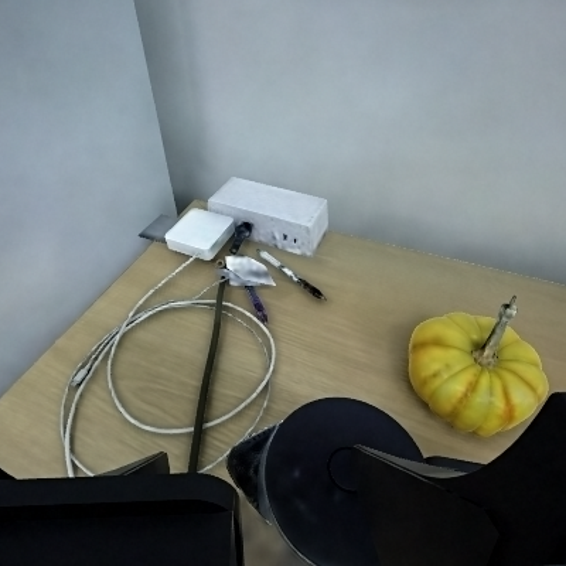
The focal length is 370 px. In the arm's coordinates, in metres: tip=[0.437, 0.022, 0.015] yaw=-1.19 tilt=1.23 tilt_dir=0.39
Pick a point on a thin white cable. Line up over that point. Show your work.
Thin white cable: at (82, 372)
Where the gripper would land: (261, 485)
Gap right in the picture ≈ -0.198 m
Gap up in the picture ≈ 0.171 m
Picture right, in the arm's axes = (cos(yaw), sin(yaw)) = (cos(-1.19), sin(-1.19)) = (0.372, -0.928)
Picture up, in the arm's axes = (-sin(yaw), cos(yaw)) = (0.928, 0.372)
Move = gap right * picture right + gap up * picture up = -0.198 * (0.372, -0.928) + 0.171 * (0.928, 0.372) = (0.085, 0.247) m
Goal = tip + move = (0.437, 0.022) + (0.085, 0.247) = (0.522, 0.269) m
Length of the move = sqrt(0.085^2 + 0.247^2) = 0.261 m
Already lined up (within 0.02 m)? 0.261 >= 0.02, so no
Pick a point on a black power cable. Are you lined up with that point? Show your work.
Black power cable: at (198, 422)
Where the gripper would land: (261, 485)
Gap right in the picture ≈ -0.061 m
Gap up in the picture ≈ 0.108 m
Picture right, in the arm's axes = (cos(yaw), sin(yaw)) = (cos(-1.19), sin(-1.19)) = (0.372, -0.928)
Picture up, in the arm's axes = (-sin(yaw), cos(yaw)) = (0.928, 0.372)
Move = gap right * picture right + gap up * picture up = -0.061 * (0.372, -0.928) + 0.108 * (0.928, 0.372) = (0.078, 0.097) m
Goal = tip + move = (0.437, 0.022) + (0.078, 0.097) = (0.515, 0.119) m
Length of the move = sqrt(0.078^2 + 0.097^2) = 0.124 m
Lined up (within 0.02 m)? 0.124 >= 0.02, so no
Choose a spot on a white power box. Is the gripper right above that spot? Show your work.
White power box: at (272, 214)
Where the gripper would land: (261, 485)
Gap right in the picture ≈ 0.023 m
Gap up in the picture ≈ 0.399 m
Picture right, in the arm's axes = (cos(yaw), sin(yaw)) = (cos(-1.19), sin(-1.19)) = (0.372, -0.928)
Picture up, in the arm's axes = (-sin(yaw), cos(yaw)) = (0.928, 0.372)
Move = gap right * picture right + gap up * picture up = 0.023 * (0.372, -0.928) + 0.399 * (0.928, 0.372) = (0.379, 0.127) m
Goal = tip + move = (0.437, 0.022) + (0.379, 0.127) = (0.816, 0.149) m
Length of the move = sqrt(0.379^2 + 0.127^2) = 0.400 m
Lined up (within 0.02 m)? 0.400 >= 0.02, so no
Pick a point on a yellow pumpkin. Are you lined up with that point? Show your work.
Yellow pumpkin: at (478, 387)
Where the gripper would land: (261, 485)
Gap right in the picture ≈ 0.201 m
Gap up in the picture ≈ 0.110 m
Picture right, in the arm's axes = (cos(yaw), sin(yaw)) = (cos(-1.19), sin(-1.19)) = (0.372, -0.928)
Picture up, in the arm's axes = (-sin(yaw), cos(yaw)) = (0.928, 0.372)
Move = gap right * picture right + gap up * picture up = 0.201 * (0.372, -0.928) + 0.110 * (0.928, 0.372) = (0.177, -0.146) m
Goal = tip + move = (0.437, 0.022) + (0.177, -0.146) = (0.614, -0.124) m
Length of the move = sqrt(0.177^2 + (-0.146)^2) = 0.229 m
Lined up (within 0.02 m)? 0.229 >= 0.02, so no
